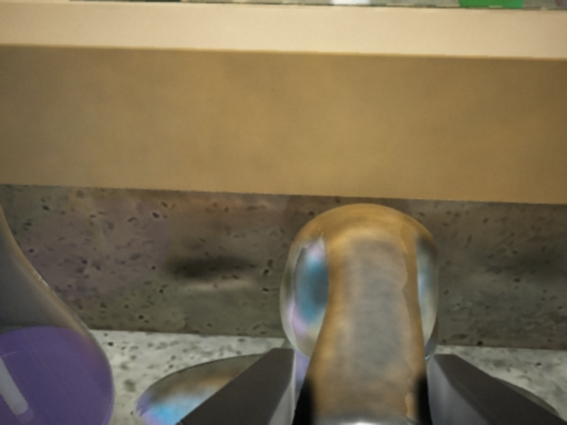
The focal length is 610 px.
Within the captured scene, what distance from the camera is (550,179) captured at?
221 mm

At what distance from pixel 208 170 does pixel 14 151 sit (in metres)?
0.073

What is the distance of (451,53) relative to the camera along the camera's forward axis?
0.647 ft

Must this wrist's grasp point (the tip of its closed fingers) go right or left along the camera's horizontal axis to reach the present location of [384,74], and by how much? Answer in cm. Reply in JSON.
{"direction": "right", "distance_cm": 2.1}

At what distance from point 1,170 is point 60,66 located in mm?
53

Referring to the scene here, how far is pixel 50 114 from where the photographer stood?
0.714 ft

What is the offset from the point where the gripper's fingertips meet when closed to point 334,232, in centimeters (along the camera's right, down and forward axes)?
(0.1, -2.4, 4.5)

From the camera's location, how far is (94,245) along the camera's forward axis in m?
0.253

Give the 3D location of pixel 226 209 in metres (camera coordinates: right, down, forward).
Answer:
(-0.022, -0.001, 0.239)

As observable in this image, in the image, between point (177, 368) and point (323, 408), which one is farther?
point (177, 368)

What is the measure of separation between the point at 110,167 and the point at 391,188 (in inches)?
4.16

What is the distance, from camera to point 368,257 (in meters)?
0.136

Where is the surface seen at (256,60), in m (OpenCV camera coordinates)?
(-0.009, -0.050, 0.201)

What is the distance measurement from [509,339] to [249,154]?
0.474 feet

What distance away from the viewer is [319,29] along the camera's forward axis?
0.201 meters

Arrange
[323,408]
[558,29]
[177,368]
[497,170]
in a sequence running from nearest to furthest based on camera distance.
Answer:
[323,408]
[558,29]
[497,170]
[177,368]

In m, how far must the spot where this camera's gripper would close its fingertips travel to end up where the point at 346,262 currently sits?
0.034

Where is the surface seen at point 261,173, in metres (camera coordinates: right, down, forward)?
(-0.008, -0.015, 0.227)

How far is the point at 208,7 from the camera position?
204 mm

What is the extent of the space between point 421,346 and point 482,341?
0.175 m

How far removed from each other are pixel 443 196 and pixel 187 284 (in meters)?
0.113

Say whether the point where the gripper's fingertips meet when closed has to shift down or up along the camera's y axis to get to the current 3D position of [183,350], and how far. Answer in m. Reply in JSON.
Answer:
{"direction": "down", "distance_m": 0.032}

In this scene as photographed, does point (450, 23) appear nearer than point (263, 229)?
Yes

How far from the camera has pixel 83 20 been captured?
0.204 m

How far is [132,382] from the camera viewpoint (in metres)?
0.259

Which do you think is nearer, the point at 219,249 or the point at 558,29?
the point at 558,29

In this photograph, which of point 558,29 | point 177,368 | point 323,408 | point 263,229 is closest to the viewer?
point 323,408
